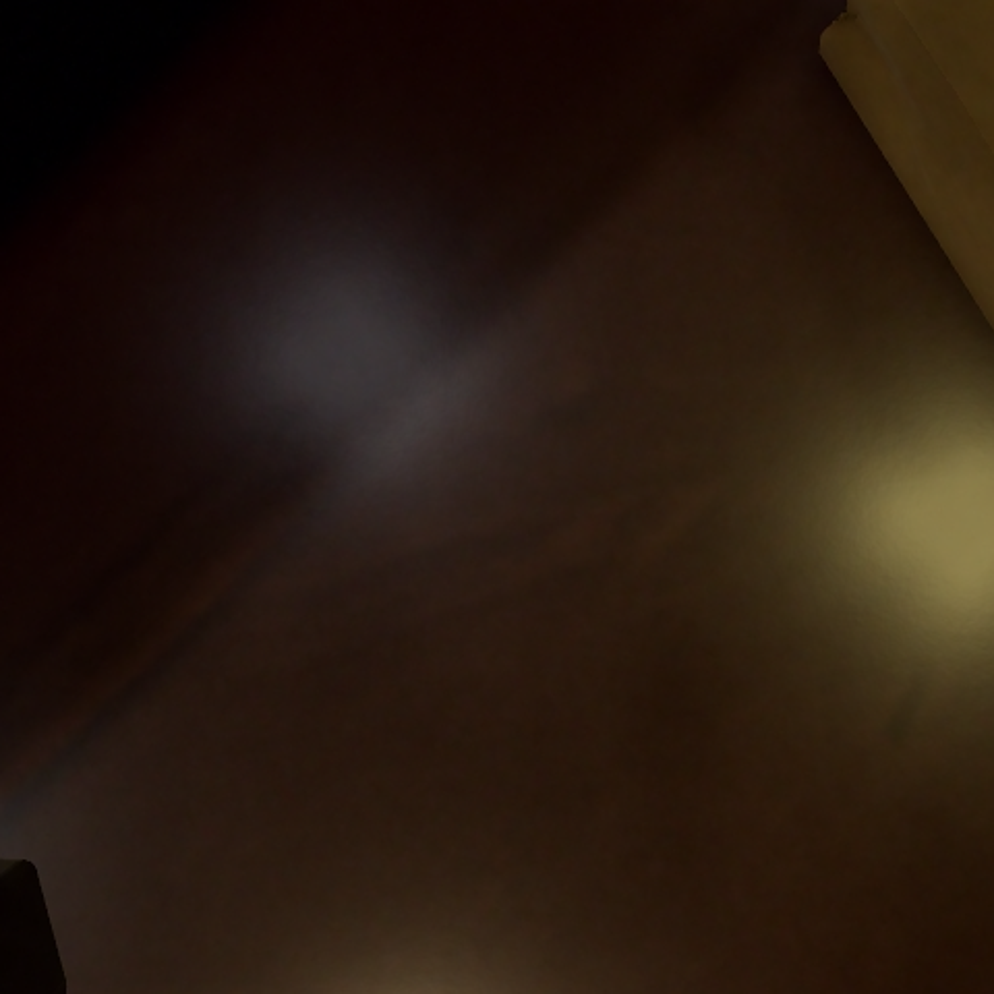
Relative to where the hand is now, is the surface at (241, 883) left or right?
left

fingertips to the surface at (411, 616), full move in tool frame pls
left 3.4 in, then down 6.1 in, then forward 11.0 in

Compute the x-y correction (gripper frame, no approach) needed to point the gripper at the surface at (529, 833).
left 2.1 in, then down 8.2 in

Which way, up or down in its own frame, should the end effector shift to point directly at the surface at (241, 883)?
down

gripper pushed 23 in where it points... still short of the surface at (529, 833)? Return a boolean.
false

